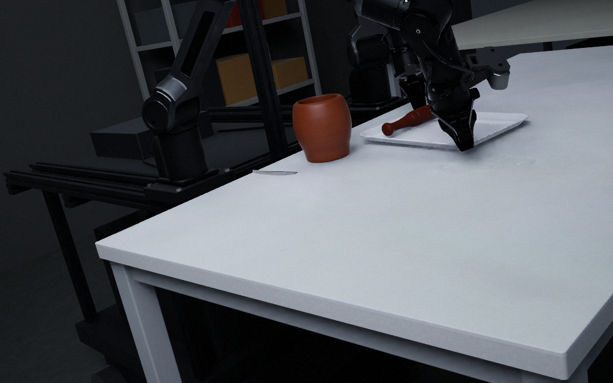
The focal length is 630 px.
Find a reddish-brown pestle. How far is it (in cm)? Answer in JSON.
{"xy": [415, 115], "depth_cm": 118.1}
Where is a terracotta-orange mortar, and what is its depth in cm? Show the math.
Pixel: (328, 124)
Edge pixels: (295, 134), (351, 122)
Span in pixels = sqrt((351 - 295)^2 + (134 - 122)^2) = 57 px
Actual span ≈ 10.1 cm
Distance from the camera = focal length * actual span / span in pixels = 630 * 10.1 / 57 = 111.6 cm
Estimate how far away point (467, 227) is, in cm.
71.5
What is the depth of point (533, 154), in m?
0.927
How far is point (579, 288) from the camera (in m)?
0.542
